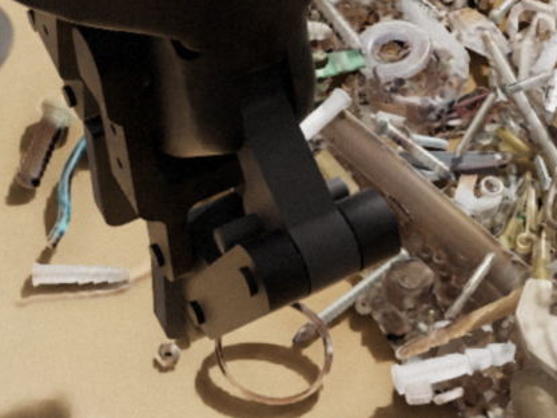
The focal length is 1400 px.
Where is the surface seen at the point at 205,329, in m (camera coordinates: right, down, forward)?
(-0.014, 0.023, 0.270)

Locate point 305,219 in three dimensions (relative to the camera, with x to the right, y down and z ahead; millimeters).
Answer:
(4, 2, 222)

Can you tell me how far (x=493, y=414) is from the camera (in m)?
0.355

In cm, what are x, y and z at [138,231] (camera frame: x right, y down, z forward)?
(-3.8, 0.6, 38.2)

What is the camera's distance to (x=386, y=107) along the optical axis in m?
0.404

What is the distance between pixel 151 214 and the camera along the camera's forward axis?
0.860 feet

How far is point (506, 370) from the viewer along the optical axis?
357 millimetres

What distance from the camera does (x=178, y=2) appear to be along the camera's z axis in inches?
7.80

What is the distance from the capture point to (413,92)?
40.7cm

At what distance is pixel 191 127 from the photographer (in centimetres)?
22.4

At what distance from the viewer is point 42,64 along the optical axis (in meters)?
0.413

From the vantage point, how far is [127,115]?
0.790ft
